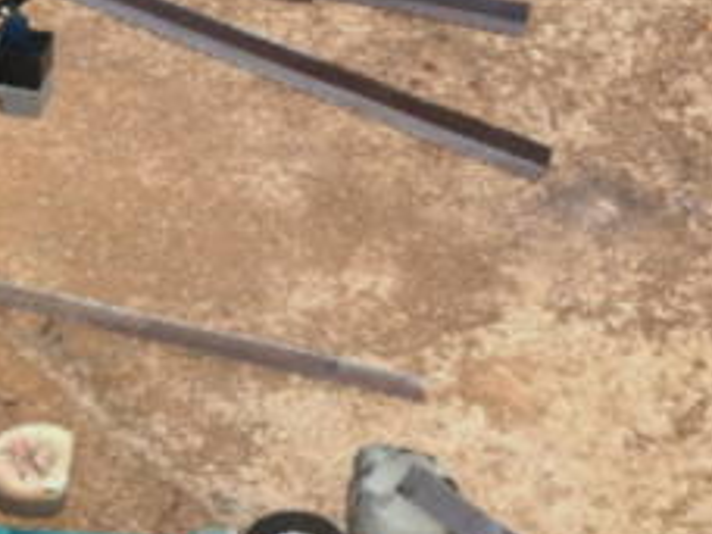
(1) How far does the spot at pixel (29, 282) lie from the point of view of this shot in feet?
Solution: ~6.7 feet
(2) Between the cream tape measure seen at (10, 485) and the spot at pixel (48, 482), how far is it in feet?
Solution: ~0.1 feet
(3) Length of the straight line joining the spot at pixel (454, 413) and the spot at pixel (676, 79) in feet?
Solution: ~1.7 feet
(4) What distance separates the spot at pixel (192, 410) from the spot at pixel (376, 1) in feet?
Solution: ~1.9 feet
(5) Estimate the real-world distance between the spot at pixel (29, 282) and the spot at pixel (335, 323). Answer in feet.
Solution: ~0.8 feet
